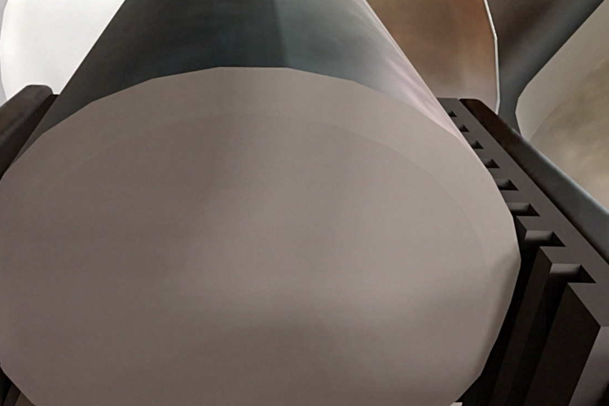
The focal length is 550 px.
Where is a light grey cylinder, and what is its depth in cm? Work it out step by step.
Location: (297, 279)
Edge pixels: (58, 96), (472, 384)
Apparent size = sqrt((472 - 58)^2 + (384 - 96)^2) = 504 px
Real size: about 4.2 cm
Distance from the camera = focal length * real size / apparent size = 550 * 4.2 / 504 = 4.6 cm
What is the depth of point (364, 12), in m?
0.061
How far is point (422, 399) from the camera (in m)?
0.050
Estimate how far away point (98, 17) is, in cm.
14.7
